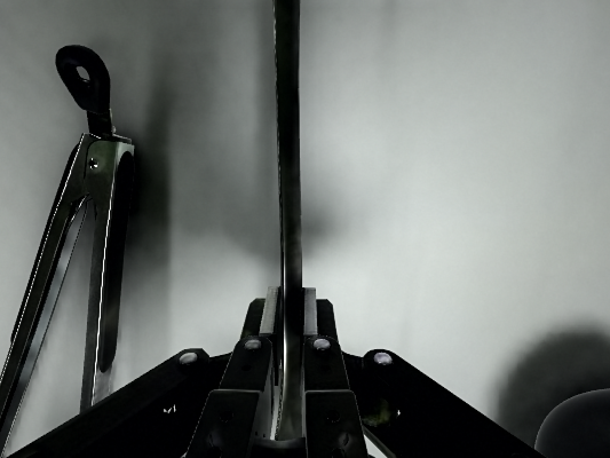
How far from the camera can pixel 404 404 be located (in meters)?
0.084

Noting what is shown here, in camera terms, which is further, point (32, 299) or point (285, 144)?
point (32, 299)

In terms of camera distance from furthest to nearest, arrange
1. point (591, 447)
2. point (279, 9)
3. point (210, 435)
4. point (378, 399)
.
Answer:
point (591, 447) → point (279, 9) → point (378, 399) → point (210, 435)

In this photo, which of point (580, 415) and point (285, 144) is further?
point (580, 415)

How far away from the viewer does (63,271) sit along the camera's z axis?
183 mm

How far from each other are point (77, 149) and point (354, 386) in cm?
16.7

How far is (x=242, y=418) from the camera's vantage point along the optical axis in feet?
0.235

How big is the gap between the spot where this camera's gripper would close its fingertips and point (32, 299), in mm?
139

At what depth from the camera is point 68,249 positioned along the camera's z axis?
182 mm

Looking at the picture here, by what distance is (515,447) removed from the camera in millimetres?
71

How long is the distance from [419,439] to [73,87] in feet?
0.609

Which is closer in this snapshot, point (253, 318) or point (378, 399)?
point (378, 399)

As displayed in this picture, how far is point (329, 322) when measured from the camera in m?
0.125

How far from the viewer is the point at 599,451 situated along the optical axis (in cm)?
14.8

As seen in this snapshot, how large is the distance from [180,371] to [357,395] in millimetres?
51

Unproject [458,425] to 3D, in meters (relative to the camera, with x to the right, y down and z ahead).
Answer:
(0.035, 0.045, 0.076)

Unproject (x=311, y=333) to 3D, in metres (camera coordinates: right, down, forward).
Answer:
(0.002, 0.035, 0.111)

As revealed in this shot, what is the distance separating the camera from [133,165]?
0.173 meters

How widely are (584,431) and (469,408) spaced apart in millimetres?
132

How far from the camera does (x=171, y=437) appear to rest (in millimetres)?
95

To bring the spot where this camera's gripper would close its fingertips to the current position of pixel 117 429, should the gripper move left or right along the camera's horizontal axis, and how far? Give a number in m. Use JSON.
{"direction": "left", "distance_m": 0.037}

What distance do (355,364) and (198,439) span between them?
52 millimetres

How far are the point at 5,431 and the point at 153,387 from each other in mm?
198

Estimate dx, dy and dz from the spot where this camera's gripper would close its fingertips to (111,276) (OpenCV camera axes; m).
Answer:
(-0.096, -0.011, 0.024)

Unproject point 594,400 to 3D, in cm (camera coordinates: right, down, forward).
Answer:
(14.7, 8.7, 16.8)

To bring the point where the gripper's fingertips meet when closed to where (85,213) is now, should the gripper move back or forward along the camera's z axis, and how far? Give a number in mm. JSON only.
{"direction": "forward", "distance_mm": 31}

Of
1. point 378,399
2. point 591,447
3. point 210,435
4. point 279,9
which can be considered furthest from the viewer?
point 591,447
